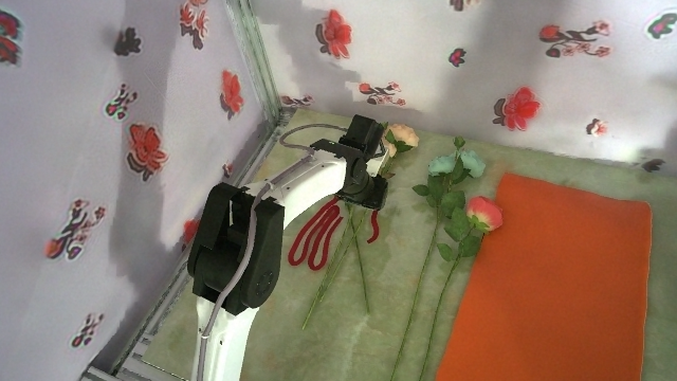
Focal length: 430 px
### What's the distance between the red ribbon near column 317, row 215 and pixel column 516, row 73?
499 mm

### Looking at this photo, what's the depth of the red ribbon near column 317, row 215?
946 mm

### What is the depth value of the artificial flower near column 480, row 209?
838 mm

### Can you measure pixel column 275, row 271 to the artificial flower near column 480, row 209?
477 mm

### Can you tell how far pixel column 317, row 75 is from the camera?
1062 mm

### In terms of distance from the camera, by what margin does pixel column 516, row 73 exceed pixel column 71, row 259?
141 mm

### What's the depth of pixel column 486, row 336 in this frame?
740 mm

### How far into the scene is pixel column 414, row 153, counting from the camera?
1025 mm

